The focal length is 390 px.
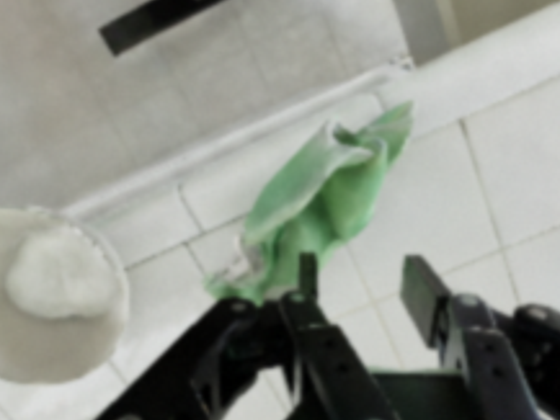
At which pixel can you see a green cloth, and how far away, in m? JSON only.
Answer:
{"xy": [285, 212], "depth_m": 0.172}

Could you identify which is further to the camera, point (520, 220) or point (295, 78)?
point (295, 78)

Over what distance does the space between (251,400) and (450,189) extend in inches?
9.81

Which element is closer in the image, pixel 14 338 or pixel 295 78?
pixel 14 338

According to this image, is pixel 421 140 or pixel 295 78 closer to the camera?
pixel 421 140

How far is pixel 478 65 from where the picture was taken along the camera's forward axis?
0.858 ft

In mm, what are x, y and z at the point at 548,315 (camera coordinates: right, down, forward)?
(81, 32, 113)

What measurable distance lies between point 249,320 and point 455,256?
0.24m

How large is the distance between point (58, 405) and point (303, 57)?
102.0 cm

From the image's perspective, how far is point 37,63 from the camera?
112.7 centimetres

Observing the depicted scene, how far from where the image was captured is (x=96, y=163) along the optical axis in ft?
3.96

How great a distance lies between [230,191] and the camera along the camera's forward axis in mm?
286

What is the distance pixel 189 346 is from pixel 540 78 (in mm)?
293

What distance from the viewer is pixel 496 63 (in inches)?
10.28

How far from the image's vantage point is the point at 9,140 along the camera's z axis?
3.894 feet

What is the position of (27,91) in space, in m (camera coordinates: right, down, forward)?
(-0.713, -0.335, 1.148)

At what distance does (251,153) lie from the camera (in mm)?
284

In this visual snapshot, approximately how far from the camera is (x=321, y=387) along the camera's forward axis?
0.08m
